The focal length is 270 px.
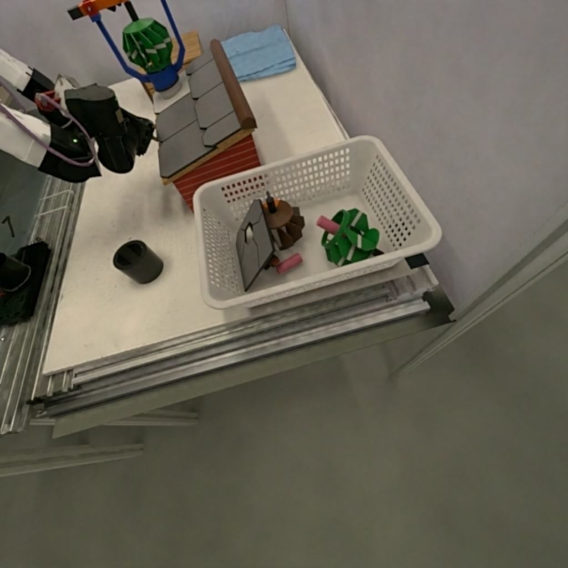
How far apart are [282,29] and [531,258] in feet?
3.90

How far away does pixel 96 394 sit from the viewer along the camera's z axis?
0.49 m

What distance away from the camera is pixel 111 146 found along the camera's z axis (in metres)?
0.45

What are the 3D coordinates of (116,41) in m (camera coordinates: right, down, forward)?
(-0.615, -0.893, 0.983)

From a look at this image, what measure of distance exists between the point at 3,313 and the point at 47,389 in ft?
0.67

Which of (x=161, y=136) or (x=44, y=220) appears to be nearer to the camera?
(x=161, y=136)

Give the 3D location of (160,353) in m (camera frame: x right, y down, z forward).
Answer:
(-0.229, 0.127, 0.493)

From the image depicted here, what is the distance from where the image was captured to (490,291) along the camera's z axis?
0.38m

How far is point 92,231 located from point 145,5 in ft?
2.89

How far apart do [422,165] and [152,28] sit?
0.61 m

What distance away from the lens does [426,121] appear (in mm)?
410

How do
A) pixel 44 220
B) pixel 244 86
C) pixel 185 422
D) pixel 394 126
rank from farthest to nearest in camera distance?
pixel 185 422, pixel 244 86, pixel 44 220, pixel 394 126

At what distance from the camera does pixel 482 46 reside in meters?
0.28

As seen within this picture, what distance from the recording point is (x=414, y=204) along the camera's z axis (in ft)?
1.31

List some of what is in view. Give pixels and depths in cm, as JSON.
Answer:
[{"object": "white plastic basket", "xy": [426, 235], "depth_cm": 38.3}, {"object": "roof", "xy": [198, 143], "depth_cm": 52.0}, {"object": "black hollow cylinder", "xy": [143, 267], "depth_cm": 51.0}, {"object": "green finned rotor", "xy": [143, 38], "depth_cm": 54.2}, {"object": "brown finned rotor", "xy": [282, 210], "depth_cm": 47.2}]

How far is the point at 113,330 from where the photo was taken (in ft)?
1.67

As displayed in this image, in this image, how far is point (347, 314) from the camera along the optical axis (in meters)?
0.48

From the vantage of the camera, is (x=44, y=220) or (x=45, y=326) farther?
(x=44, y=220)
